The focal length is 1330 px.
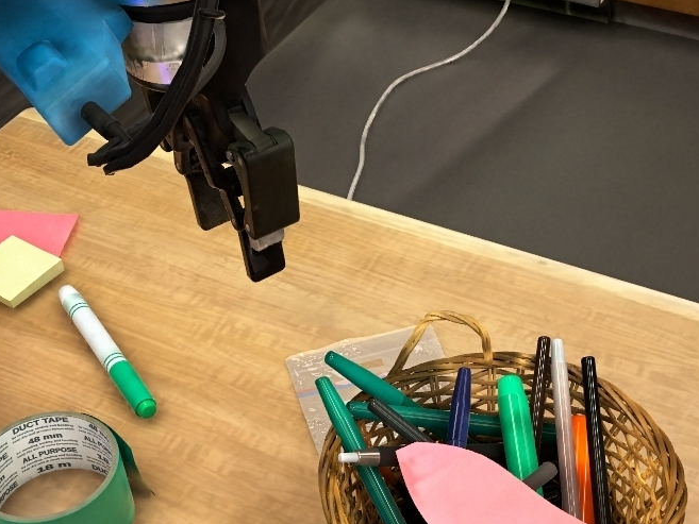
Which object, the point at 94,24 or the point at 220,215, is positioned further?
the point at 220,215

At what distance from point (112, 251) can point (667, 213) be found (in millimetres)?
1788

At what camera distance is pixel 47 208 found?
3.283ft

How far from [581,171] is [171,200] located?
5.845ft

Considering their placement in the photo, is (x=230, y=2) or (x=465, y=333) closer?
(x=230, y=2)

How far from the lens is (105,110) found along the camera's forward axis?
0.58 m

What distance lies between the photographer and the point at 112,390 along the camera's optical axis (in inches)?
33.46

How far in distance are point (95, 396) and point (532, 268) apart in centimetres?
31.3

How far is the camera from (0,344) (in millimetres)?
887

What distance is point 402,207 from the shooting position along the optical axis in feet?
8.53

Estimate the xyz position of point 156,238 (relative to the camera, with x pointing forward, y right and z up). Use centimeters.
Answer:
(96.9, -14.0, 1.7)

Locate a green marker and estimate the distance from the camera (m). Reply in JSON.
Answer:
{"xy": [508, 398], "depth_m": 0.673}

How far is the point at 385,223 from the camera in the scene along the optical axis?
973 millimetres

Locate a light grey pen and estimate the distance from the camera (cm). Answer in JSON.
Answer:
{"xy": [559, 379], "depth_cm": 67.9}

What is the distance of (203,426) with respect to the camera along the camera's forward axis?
0.82 metres

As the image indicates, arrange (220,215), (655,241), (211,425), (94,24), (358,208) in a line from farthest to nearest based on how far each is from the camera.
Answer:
(655,241) → (358,208) → (211,425) → (220,215) → (94,24)

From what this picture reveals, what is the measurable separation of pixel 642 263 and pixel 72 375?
1.75m

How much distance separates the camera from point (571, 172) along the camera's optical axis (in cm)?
267.3

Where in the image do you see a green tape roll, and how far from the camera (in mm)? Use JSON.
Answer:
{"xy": [94, 441], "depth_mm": 774}

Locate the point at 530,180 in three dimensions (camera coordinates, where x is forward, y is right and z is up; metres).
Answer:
(2.658, 0.362, 0.164)
